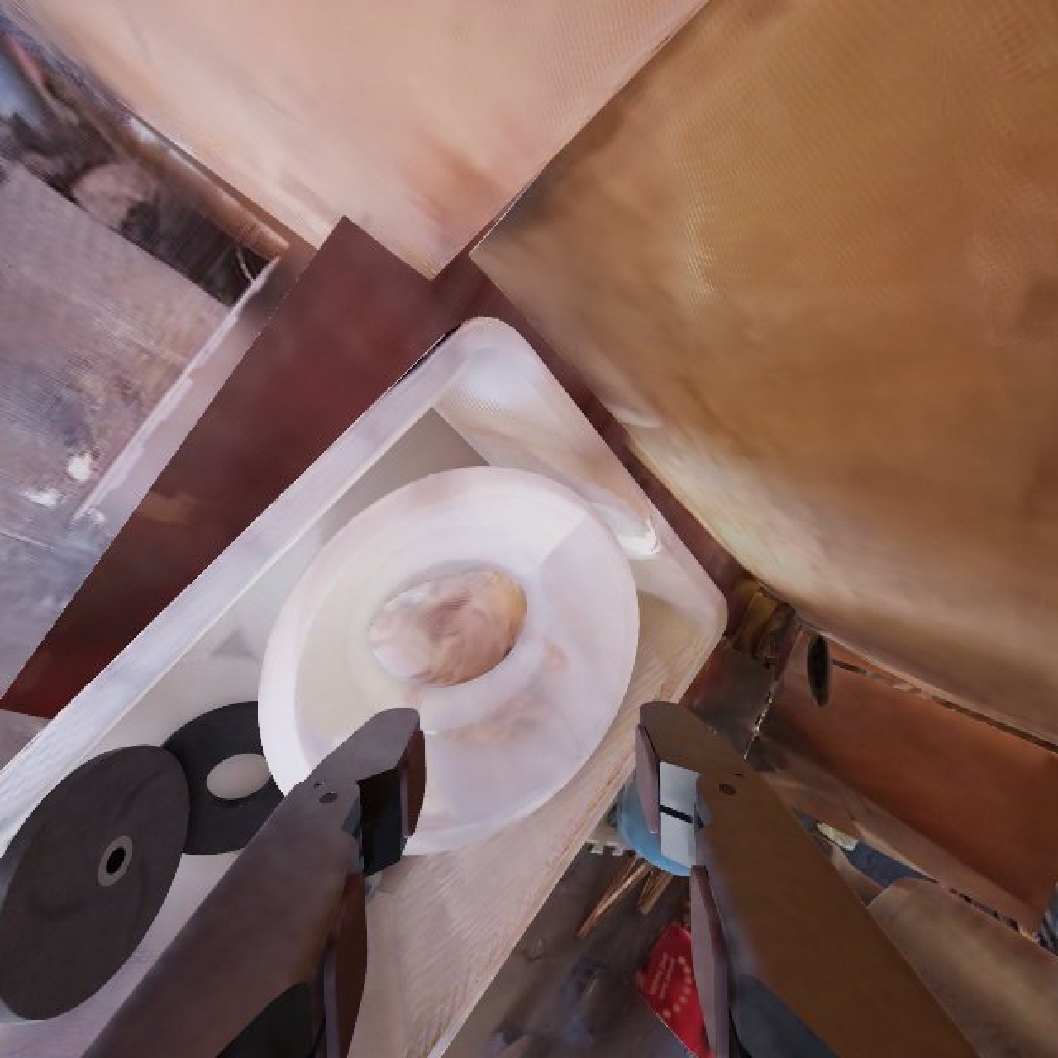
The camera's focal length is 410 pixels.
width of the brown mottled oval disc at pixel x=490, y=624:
18 cm.
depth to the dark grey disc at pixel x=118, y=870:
29 cm.
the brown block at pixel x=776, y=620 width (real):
11 cm.
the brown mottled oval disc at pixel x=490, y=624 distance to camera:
47 cm.
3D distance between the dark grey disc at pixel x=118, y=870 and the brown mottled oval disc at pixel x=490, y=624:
34 cm.
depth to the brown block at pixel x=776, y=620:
96 cm.
